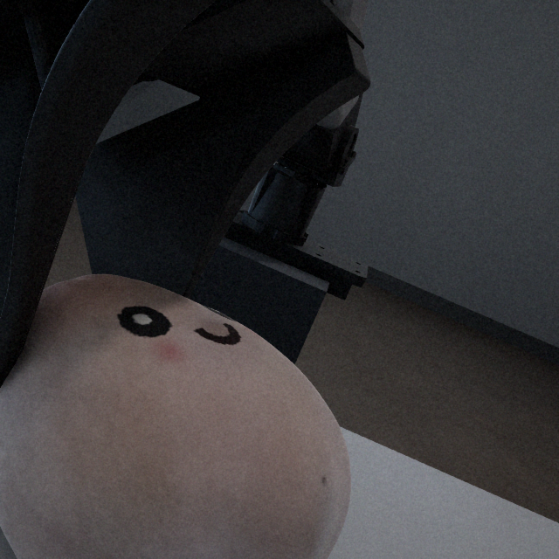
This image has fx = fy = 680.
1. how far away is pixel (233, 548) from pixel (250, 64)
[a] 2.6 inches [b] 1.4 inches [c] 5.1 inches [d] 0.7 inches
[c]
2. Which is nearer in depth, pixel (233, 548) or pixel (250, 64)?
[a] pixel (250, 64) [b] pixel (233, 548)
[b]
3. Guess how far pixel (50, 389) is from the lens.
[a] 5.5 inches [b] 8.4 inches
[a]
4. Does pixel (116, 396) appear deeper in the image than pixel (336, 555)?
[a] No [b] Yes
[a]
5. For the log: distance between pixel (336, 555) and pixel (45, 187)?
[a] 6.8 inches [b] 13.8 inches [c] 27.9 inches
[a]
6. At what distance from the camera does pixel (208, 519) appear?
[a] 14.1 inches [b] 8.6 inches [c] 5.3 inches [d] 23.0 inches
[c]
7. Depth of pixel (45, 187) from the viewer?
[a] 10.9 inches [b] 2.4 inches [c] 5.2 inches
[c]
